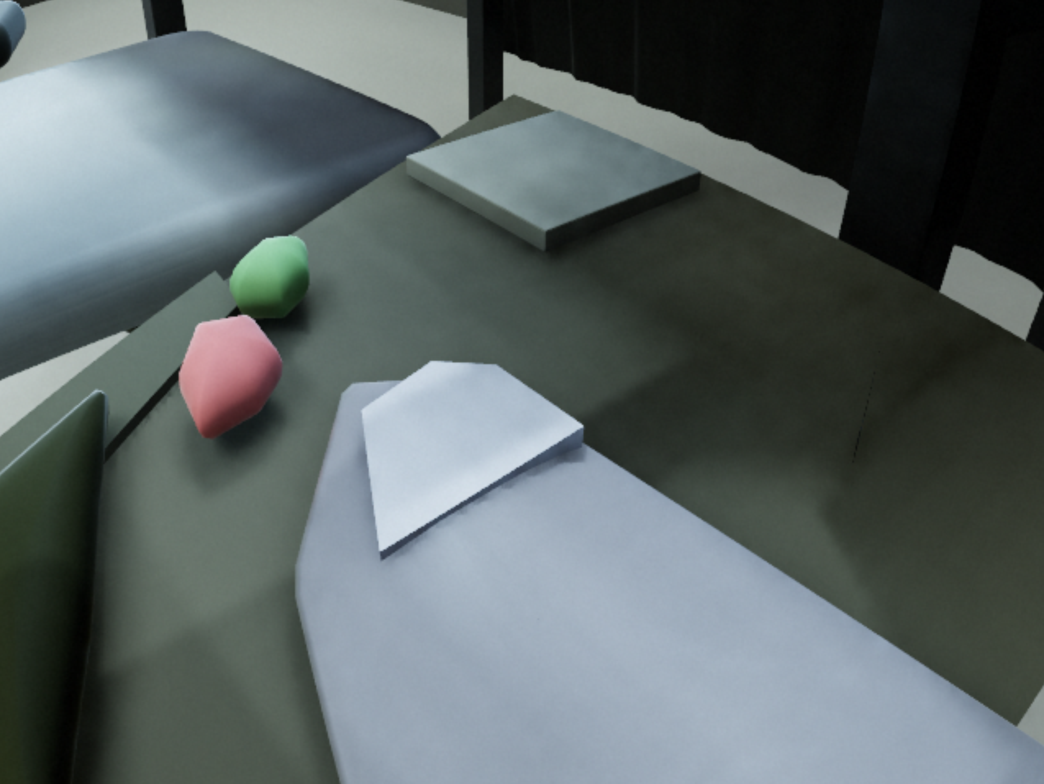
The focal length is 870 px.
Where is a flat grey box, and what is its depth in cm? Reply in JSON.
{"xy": [505, 174], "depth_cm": 42.4}
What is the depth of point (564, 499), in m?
0.242
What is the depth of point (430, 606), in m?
0.213
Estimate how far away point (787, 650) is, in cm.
20.1
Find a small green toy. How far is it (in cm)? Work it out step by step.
Position in the image: (267, 278)
Edge pixels: (231, 277), (309, 277)
Size in pixels = 309 - 231 = 78 px
Real size ≈ 3.2 cm
Depth = focal length · real size / size in pixels = 870 · 3.2 / 78 = 35.7 cm
